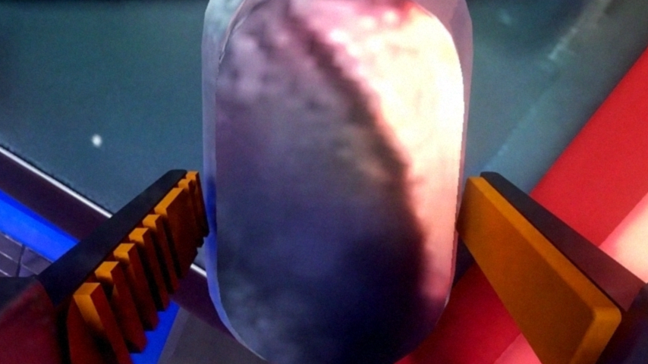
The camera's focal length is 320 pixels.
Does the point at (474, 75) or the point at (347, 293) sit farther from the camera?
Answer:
point at (474, 75)
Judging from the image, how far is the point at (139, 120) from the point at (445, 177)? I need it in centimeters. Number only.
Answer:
16.1
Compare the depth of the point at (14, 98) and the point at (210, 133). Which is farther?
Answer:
point at (14, 98)
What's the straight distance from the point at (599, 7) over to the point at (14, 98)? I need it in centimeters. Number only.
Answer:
28.4
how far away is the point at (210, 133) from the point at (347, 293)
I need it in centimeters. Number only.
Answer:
4.8
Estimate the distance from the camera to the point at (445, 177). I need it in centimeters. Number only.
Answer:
6.2
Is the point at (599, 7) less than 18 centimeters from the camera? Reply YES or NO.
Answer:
YES
